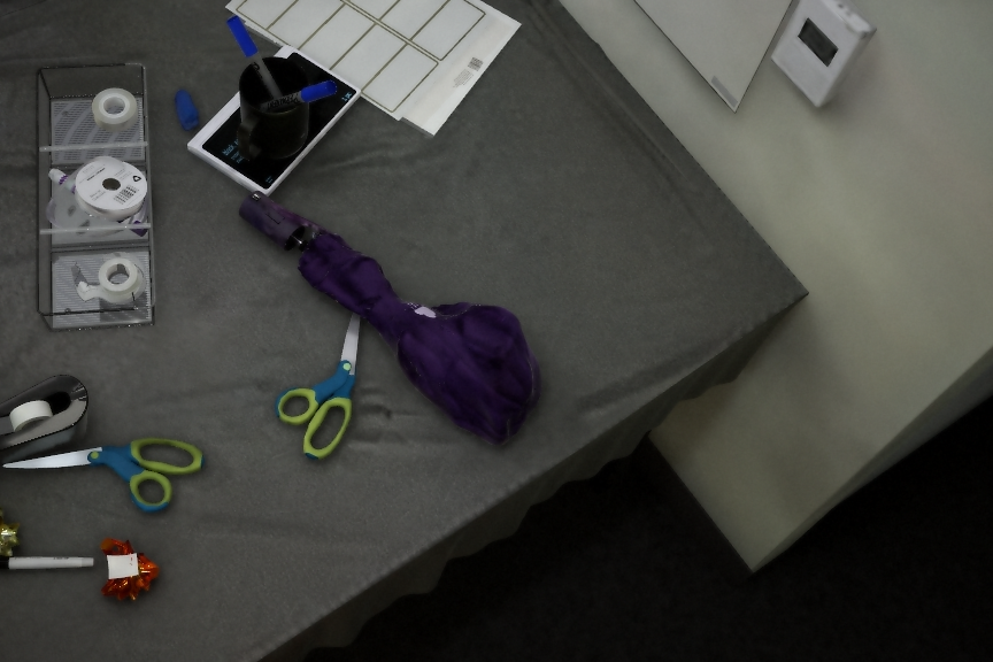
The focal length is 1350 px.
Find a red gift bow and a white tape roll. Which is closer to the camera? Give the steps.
Red gift bow: pixel (130, 580), depth: about 138.2 cm
White tape roll: pixel (86, 290), depth: about 154.6 cm
Depths: 138.2 < 154.6
Closer: red gift bow
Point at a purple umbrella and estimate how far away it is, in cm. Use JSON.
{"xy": [464, 345], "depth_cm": 148.6}
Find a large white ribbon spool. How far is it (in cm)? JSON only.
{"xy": [93, 195], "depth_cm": 156.2}
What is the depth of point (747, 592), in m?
2.23
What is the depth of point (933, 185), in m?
1.38
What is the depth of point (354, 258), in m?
1.53
